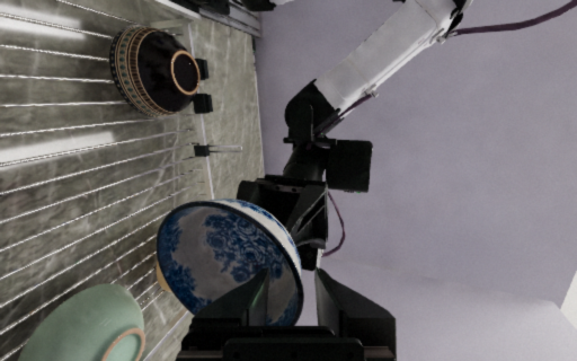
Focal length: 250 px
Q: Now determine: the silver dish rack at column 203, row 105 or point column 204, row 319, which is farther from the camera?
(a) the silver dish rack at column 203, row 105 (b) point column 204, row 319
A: (a) the silver dish rack at column 203, row 105
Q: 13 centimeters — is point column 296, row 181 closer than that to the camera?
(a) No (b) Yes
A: (a) No
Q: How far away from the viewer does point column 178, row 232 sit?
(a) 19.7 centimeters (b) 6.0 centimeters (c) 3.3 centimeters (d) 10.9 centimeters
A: (a) 19.7 centimeters
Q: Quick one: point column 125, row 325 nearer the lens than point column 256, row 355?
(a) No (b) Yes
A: (a) No
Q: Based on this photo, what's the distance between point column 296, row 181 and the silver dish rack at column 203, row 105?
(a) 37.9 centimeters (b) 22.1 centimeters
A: (b) 22.1 centimeters
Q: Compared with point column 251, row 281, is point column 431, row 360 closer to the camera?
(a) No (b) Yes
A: (a) No
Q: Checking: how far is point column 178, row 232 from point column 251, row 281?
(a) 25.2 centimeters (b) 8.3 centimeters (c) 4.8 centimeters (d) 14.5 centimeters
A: (b) 8.3 centimeters
